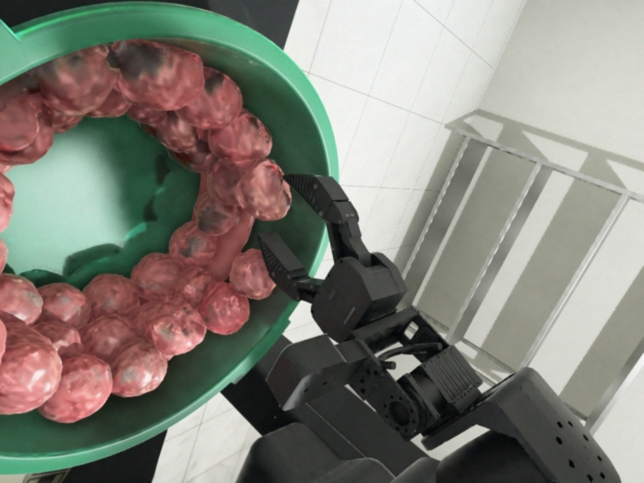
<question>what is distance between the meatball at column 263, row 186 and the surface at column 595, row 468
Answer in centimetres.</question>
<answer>Just about 38.0 cm.</answer>
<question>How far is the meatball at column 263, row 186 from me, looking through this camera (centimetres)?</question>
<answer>48.1 cm, roughly.</answer>
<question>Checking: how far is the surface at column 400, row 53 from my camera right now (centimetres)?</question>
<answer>Around 215.9 cm.</answer>
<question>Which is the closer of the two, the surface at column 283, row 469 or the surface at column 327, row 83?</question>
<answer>Closer: the surface at column 283, row 469</answer>
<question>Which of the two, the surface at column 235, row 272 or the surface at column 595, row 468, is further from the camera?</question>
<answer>Looks like the surface at column 235, row 272.</answer>
